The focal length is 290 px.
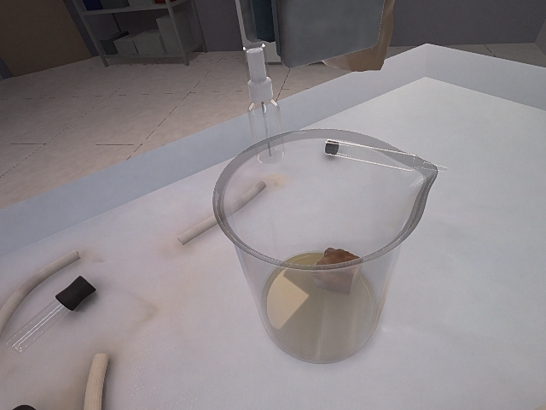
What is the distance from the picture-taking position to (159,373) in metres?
0.156

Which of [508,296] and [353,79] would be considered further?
[353,79]

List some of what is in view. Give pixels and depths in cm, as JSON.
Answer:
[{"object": "short hose", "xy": [194, 233], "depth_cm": 22.0}, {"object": "small clear bottle", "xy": [265, 125], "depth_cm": 24.9}, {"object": "vial", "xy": [26, 339], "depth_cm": 17.0}, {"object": "clear beaker", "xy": [355, 207], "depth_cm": 15.2}]

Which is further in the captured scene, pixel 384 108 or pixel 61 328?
pixel 384 108

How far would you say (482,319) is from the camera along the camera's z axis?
0.156 m

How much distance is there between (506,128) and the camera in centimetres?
27.6

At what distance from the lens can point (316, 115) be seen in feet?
1.126

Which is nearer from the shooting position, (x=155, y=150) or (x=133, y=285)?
(x=133, y=285)

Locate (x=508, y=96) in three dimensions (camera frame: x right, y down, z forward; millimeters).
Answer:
(261, -119, 318)

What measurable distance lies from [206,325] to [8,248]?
0.200 meters

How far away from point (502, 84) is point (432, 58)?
0.124 metres

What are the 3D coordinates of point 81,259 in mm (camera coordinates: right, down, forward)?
(-148, 42, 222)

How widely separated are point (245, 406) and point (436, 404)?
8.9cm

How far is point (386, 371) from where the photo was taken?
0.144 metres

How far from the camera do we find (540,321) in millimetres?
152

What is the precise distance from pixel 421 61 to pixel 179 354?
19.01 inches

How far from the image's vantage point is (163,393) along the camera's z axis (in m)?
0.149

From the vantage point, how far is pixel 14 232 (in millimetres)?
261
